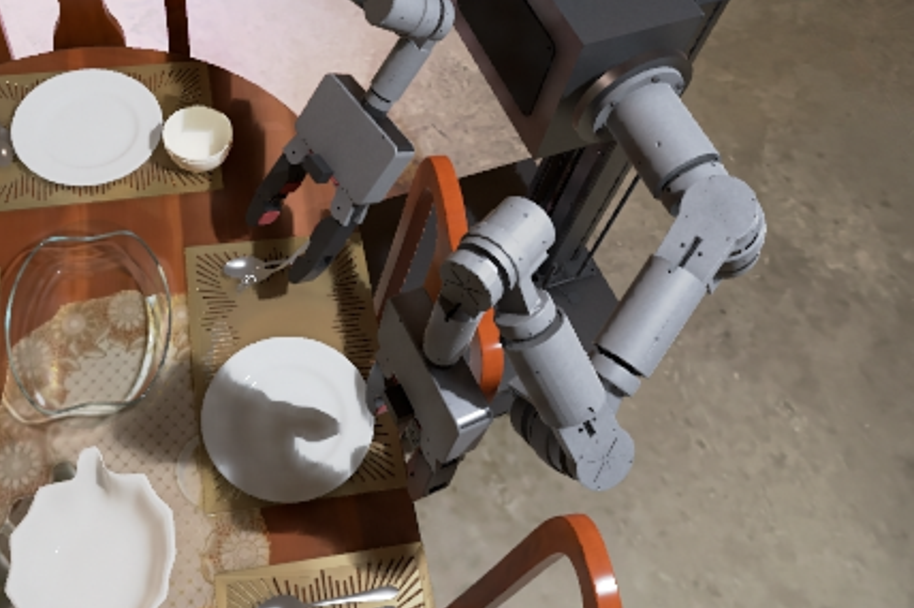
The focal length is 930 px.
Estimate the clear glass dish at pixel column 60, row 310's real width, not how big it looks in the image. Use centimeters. about 25 centimetres
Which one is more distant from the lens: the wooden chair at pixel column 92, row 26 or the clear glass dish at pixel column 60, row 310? the wooden chair
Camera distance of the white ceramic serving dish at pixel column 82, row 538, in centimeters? about 130 centimetres
